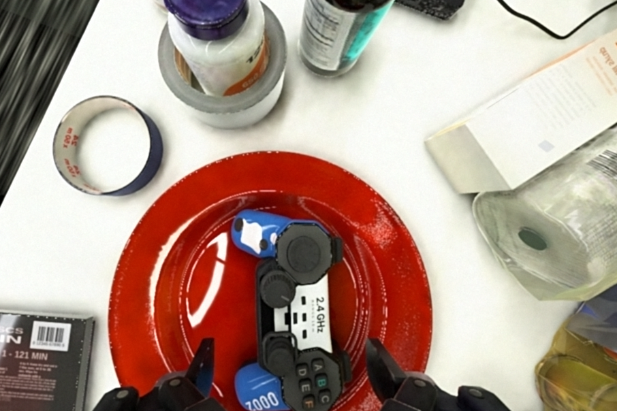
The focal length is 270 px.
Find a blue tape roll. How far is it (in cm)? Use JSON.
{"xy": [72, 122], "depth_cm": 24.2}
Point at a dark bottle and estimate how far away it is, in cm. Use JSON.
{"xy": [337, 27], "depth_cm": 18.6}
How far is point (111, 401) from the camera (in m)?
0.101
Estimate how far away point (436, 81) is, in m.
0.261
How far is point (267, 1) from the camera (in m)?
0.269
